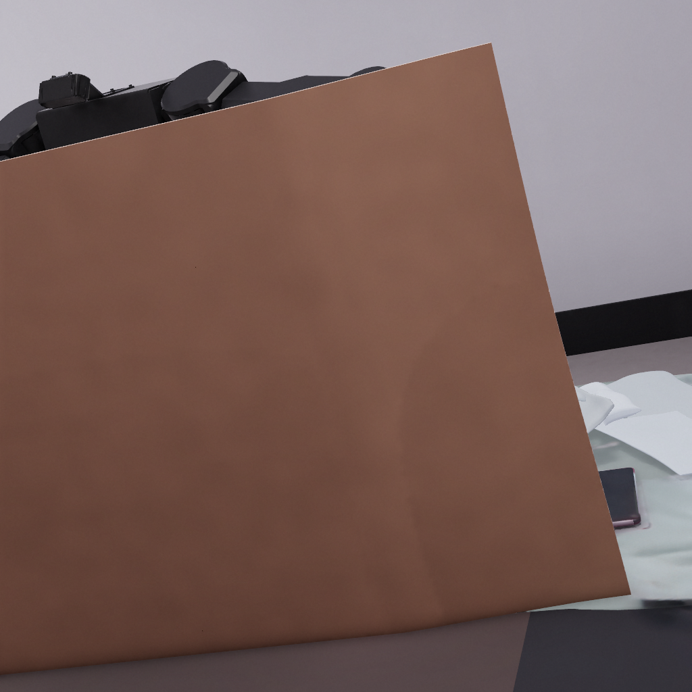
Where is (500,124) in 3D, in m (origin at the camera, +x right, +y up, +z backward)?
(0.151, 0.216, -1.270)

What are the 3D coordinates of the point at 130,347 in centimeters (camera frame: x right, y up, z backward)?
(-23.0, -0.2, -138.7)

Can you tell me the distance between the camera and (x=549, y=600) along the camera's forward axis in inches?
55.52

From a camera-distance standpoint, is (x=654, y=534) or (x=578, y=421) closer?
(x=578, y=421)

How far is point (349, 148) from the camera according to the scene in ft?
4.193

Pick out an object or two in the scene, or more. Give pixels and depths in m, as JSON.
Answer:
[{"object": "large cardboard sheet", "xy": [391, 440], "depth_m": 1.368}]

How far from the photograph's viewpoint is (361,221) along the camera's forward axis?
4.265ft

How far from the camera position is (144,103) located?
2.036m

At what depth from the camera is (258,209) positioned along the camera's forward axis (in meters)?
1.303

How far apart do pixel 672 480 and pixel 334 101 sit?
0.692 metres

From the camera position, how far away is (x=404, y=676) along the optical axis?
135.1cm

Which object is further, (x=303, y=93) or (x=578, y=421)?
(x=578, y=421)

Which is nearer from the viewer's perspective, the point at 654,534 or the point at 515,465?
the point at 515,465

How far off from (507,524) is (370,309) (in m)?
0.279

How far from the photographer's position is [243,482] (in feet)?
4.642

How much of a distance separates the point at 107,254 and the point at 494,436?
44.7cm

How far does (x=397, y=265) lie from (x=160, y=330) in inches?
10.33

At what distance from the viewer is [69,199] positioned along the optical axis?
1341 mm
